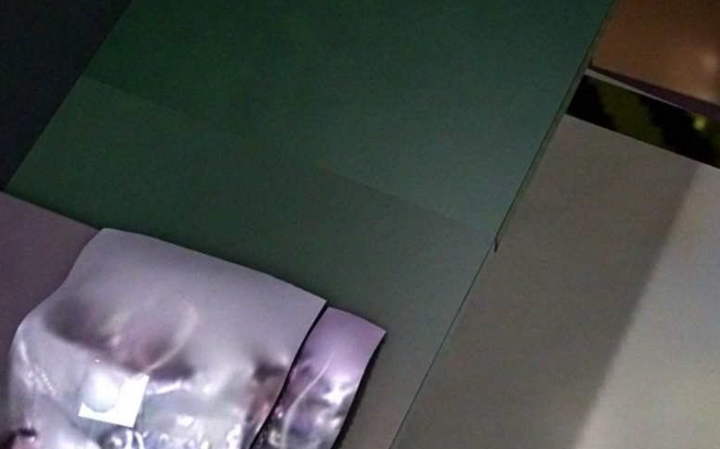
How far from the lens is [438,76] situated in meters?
1.86

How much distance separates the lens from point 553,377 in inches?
96.84

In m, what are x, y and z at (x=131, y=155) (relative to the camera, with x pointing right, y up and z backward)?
(-0.245, 0.075, -1.826)

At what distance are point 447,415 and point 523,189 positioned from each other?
2.310 ft

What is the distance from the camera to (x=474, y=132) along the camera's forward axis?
1825mm

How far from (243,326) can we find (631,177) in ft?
3.75

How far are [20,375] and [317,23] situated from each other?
536 millimetres

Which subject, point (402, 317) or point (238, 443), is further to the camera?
point (402, 317)

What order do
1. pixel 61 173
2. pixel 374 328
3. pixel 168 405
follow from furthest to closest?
pixel 61 173, pixel 374 328, pixel 168 405

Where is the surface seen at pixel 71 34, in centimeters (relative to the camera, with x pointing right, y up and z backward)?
(-32.5, 21.4, -191.5)

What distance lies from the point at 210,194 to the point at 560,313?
2.825 feet

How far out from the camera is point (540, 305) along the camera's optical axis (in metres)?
2.52

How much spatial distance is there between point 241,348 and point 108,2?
520 millimetres

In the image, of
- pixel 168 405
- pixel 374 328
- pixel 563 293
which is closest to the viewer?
pixel 168 405

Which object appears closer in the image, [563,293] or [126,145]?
[126,145]

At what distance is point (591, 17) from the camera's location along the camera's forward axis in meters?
1.90

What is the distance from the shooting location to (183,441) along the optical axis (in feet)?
5.20

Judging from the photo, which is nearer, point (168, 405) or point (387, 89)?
point (168, 405)

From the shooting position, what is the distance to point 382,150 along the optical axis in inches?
71.54

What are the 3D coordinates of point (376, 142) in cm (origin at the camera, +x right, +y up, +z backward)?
(1.7, 8.8, -182.3)

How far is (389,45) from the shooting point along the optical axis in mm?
1886

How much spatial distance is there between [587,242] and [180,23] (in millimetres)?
892

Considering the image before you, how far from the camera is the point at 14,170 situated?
1.83 metres
